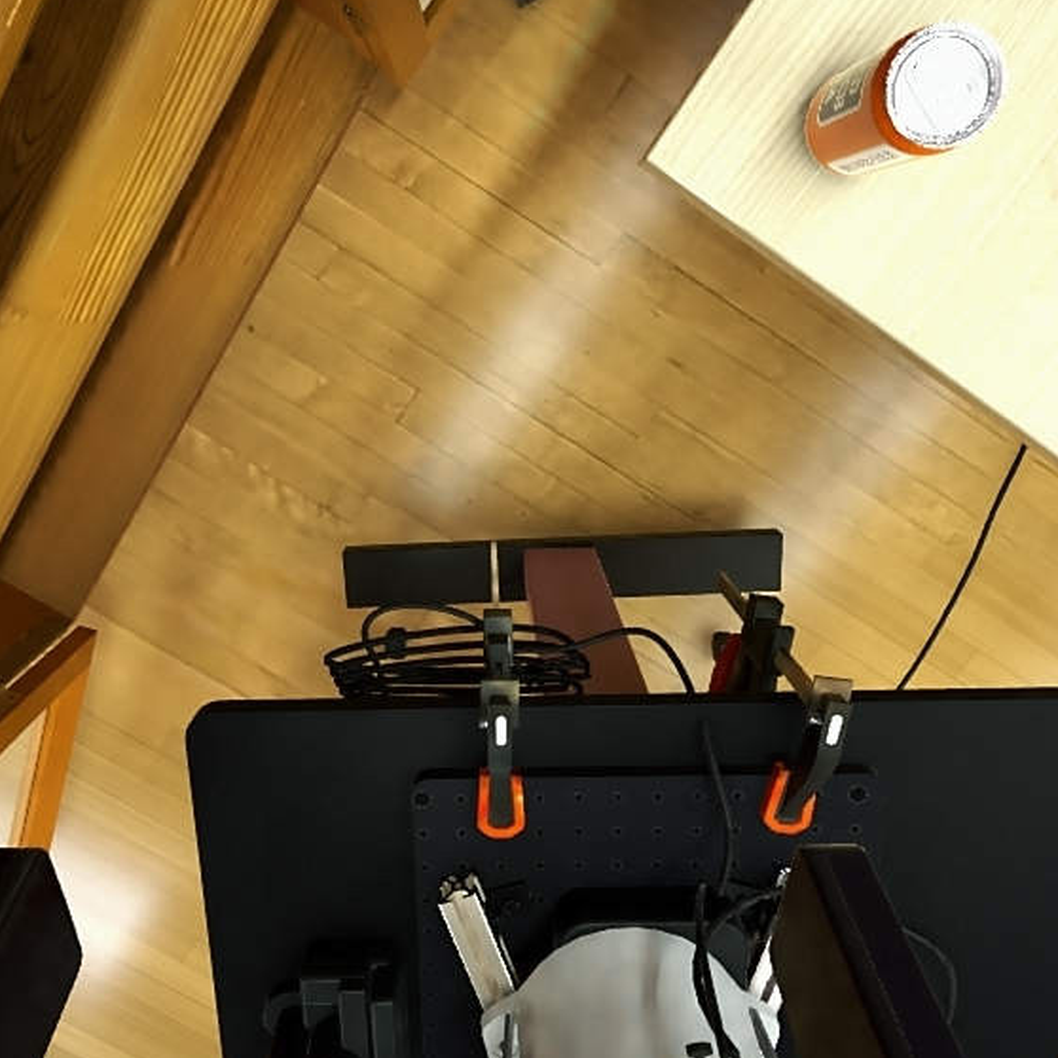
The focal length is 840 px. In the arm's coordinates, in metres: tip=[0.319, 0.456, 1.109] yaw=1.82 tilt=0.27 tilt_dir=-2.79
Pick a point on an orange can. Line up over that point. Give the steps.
Orange can: pixel (905, 110)
Going straight down, the gripper lands at: (486, 325)
Error right in the image ≈ 0.199 m
Error up in the image ≈ 0.143 m
Image right, in the arm's axes = (cos(yaw), sin(yaw)) = (cos(1.82), sin(1.82)) = (-0.247, 0.969)
Image up, in the arm's axes = (-sin(yaw), cos(yaw)) = (-0.969, -0.247)
Move = error right · image right + error up · image up = 0.199 · (-0.247, 0.969) + 0.143 · (-0.969, -0.247) = (-0.188, 0.158) m
Target = tip + move = (0.319, 0.456) + (-0.188, 0.158) = (0.131, 0.614) m
Length of the move = √((-0.188)² + 0.158²) = 0.246 m
Already lined up (within 0.02 m)? 0.246 ≥ 0.02, so no
